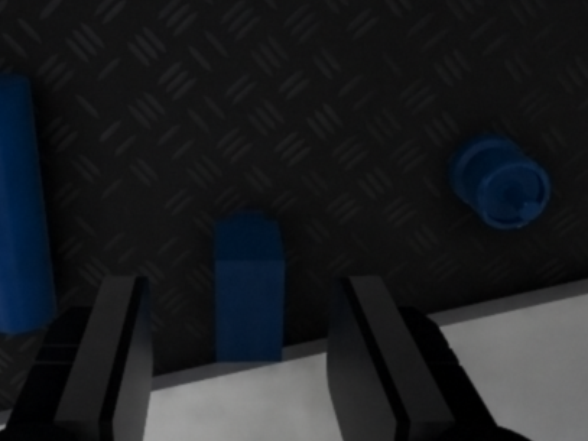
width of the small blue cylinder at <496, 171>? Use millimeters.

~13 millimetres

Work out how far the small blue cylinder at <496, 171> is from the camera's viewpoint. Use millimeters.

~120 millimetres

